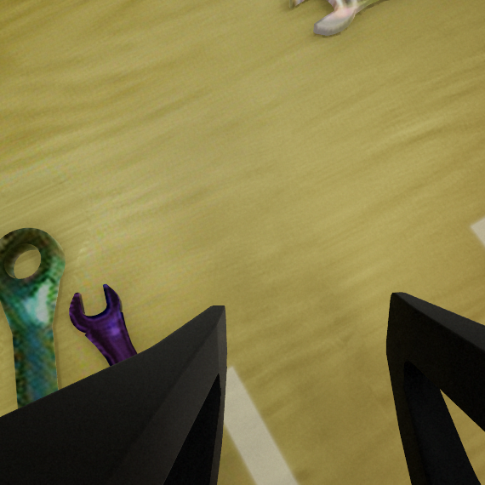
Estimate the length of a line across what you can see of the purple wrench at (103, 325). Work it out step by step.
Actual span ≈ 1.4 cm
Opposite edges: (82, 332), (124, 319)
Span in pixels = √((124 − 82)² + (332 − 319)²) = 44 px
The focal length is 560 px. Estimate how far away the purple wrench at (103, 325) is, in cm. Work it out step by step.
Depth = focal length × actual span ÷ span in pixels = 560 × 1.4 ÷ 44 = 17.8 cm
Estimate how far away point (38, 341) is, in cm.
18.7
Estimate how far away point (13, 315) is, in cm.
18.9
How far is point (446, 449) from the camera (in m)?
0.09
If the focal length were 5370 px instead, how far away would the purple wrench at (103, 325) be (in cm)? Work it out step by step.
Depth = focal length × actual span ÷ span in pixels = 5370 × 1.4 ÷ 44 = 170.9 cm
